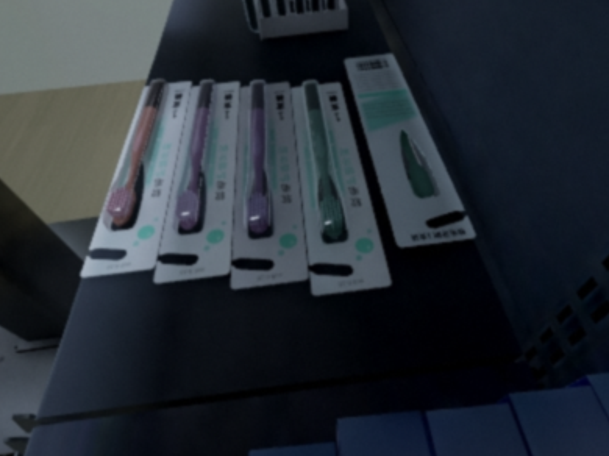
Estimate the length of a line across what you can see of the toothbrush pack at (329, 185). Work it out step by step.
Physical size ≈ 5.1 cm
Edge pixels: (301, 189), (365, 181)
Size in the image = sqrt((365 - 301)^2 + (189 - 181)^2) = 64 px
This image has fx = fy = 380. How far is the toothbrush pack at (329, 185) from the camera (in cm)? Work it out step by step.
Distance = focal length * physical size / size in the image = 380 * 5.1 / 64 = 30.3 cm
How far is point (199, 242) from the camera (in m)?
0.277
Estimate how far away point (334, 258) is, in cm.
26.1
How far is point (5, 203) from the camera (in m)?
0.656
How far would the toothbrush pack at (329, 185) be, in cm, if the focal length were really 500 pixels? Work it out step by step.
Distance = focal length * physical size / size in the image = 500 * 5.1 / 64 = 39.8 cm
